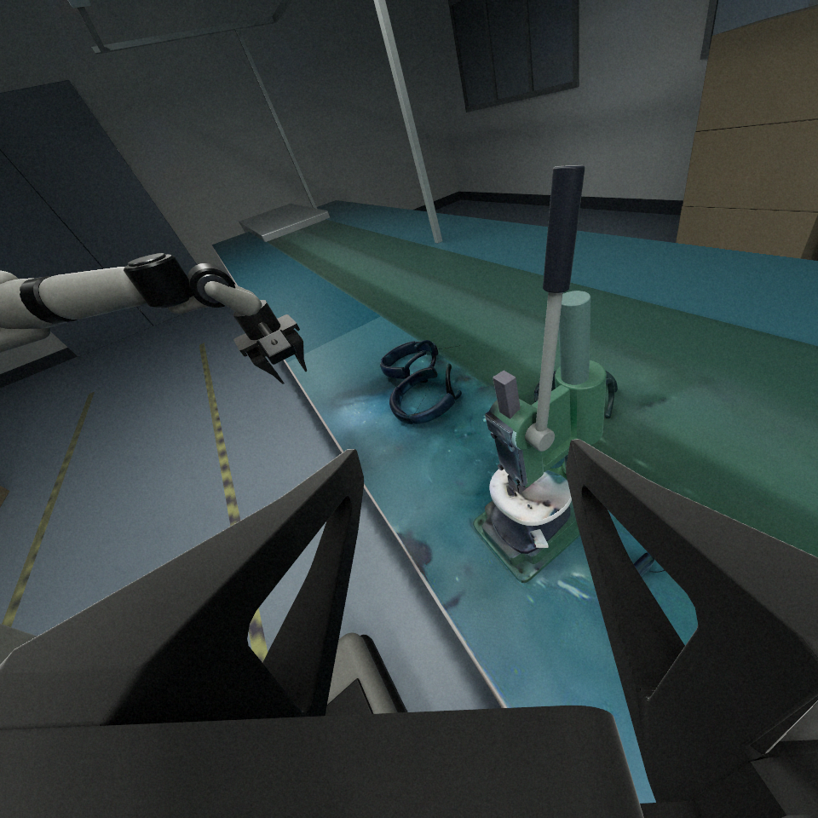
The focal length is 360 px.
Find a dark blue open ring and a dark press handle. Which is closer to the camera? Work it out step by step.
Dark blue open ring: pixel (432, 374), depth ≈ 85.9 cm
Dark press handle: pixel (556, 244), depth ≈ 27.1 cm
Comparison: 27.1 < 85.9
Answer: dark press handle
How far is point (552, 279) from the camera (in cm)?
28.6
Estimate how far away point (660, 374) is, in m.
0.744
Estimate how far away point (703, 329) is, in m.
0.824
